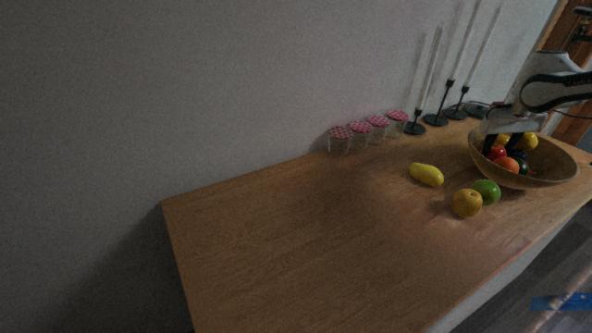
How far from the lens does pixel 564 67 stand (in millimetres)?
741

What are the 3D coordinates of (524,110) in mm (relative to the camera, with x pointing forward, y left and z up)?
(842, -685, 168)

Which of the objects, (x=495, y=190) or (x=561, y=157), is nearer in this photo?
(x=495, y=190)

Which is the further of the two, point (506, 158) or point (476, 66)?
point (476, 66)

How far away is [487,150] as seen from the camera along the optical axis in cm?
95.5

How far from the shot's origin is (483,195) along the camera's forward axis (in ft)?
2.754

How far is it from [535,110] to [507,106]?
0.438 feet

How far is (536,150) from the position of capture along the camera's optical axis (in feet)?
3.300

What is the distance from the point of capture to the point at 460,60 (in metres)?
1.148

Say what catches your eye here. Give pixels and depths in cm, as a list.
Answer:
- black candle holder [413,130]: 123.3 cm
- yellow round fruit [467,203]: 80.2 cm
- white candle [429,75]: 110.4 cm
- clear jar [357,141]: 107.6 cm

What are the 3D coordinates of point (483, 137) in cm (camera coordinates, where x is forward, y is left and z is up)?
(105.0, -70.1, 10.9)

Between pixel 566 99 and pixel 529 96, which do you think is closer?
pixel 566 99

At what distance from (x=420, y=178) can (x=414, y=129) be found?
37.3cm

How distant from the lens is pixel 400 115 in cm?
115.8

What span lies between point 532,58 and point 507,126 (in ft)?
0.668

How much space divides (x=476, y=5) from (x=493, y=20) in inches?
6.00

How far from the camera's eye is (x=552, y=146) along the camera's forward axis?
97.2 centimetres

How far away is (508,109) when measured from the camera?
2.863 ft
